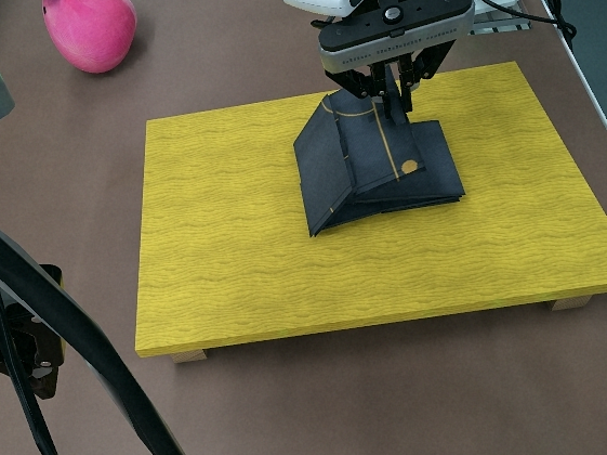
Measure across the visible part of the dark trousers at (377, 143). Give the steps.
Actual size ≈ 18.8 cm
Opposite edges: (297, 164), (441, 128)
Apparent size = √((441 − 297)² + (164 − 128)²) = 148 px
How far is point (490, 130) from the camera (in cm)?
71.4
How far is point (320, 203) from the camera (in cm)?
64.0
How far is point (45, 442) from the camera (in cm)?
21.0
